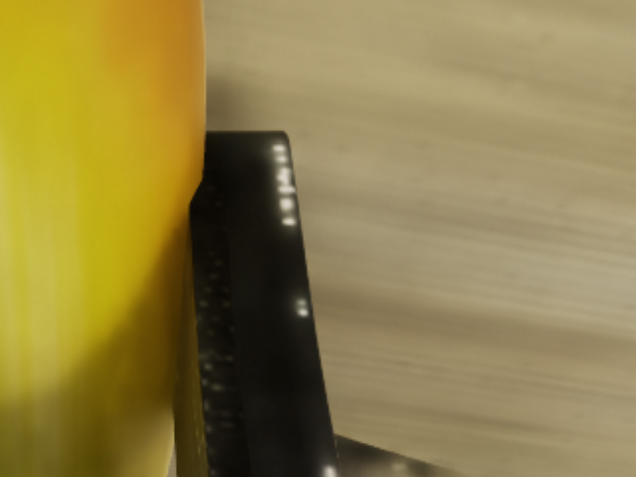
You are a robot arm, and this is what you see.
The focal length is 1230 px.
the spot at pixel (385, 282) range from camera - 12.9 cm.
distance between the spot at pixel (472, 179) and the spot at pixel (629, 80) - 1.6 cm.
the spot at pixel (256, 329) distance to camera - 7.6 cm.
farther item, the spot at pixel (472, 179) vs the spot at pixel (147, 44) - The spot at pixel (472, 179).
closest between the spot at pixel (629, 80) and the spot at pixel (48, 16) - The spot at pixel (48, 16).
distance from camera to the spot at pixel (391, 438) - 14.8 cm.
